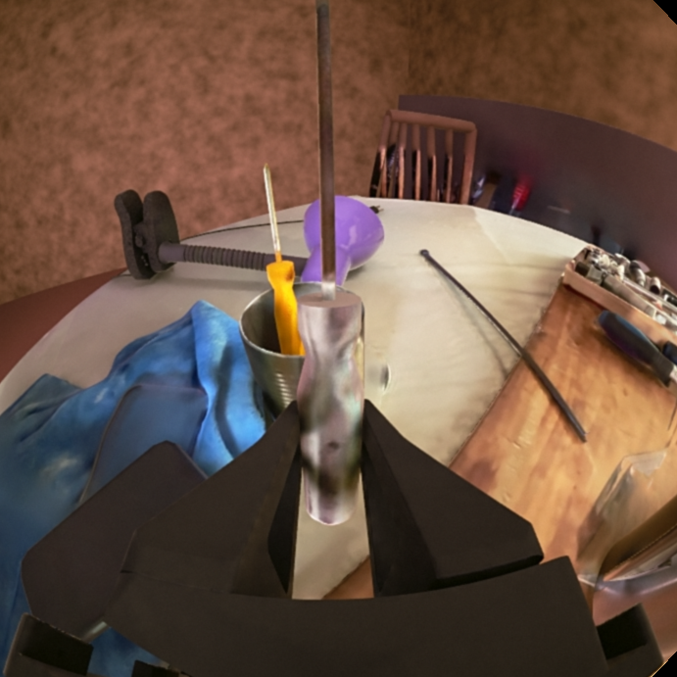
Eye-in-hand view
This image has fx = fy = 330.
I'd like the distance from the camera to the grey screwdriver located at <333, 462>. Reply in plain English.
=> It's roughly 3.8in from the lens.
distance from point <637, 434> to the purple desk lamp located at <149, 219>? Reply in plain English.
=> About 22.7in.
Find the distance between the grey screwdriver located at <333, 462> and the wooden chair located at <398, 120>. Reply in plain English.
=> Around 35.2in, point to point.
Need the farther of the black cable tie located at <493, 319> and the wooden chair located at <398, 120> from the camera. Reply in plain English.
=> Farther: the wooden chair
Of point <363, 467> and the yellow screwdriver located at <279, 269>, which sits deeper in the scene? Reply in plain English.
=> The yellow screwdriver located at <279, 269> is deeper.
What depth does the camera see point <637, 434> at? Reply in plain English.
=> Somewhere near 7.6in.
